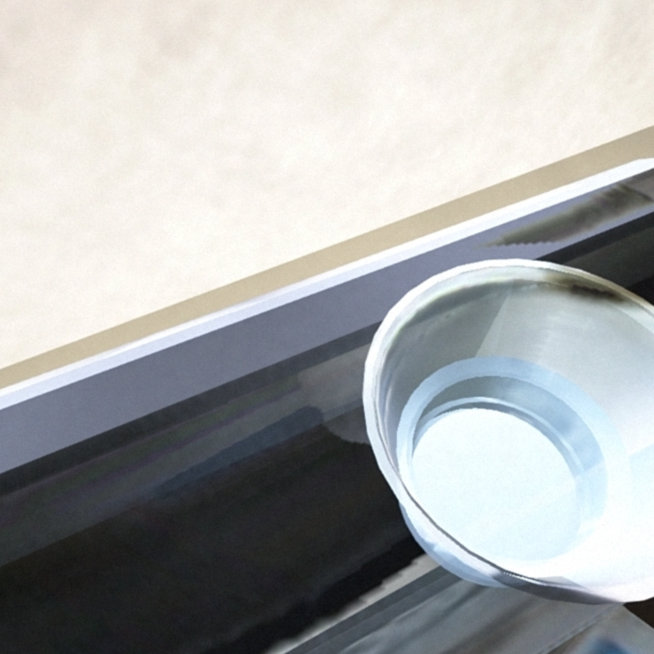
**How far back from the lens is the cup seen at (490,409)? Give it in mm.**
Roughly 158 mm from the viewpoint.

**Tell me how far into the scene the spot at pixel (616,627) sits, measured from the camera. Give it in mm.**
Around 219 mm.

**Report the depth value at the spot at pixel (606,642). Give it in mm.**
216 mm or so.

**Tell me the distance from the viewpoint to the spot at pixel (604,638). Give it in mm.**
Looks like 217 mm.

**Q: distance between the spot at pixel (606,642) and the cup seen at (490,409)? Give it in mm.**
Best guess: 128 mm.

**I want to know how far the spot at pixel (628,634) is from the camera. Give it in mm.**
218 mm, roughly.

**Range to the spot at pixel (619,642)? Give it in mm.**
It's 216 mm away.

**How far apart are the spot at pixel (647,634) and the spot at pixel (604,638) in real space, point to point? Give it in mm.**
Roughly 17 mm in a straight line.

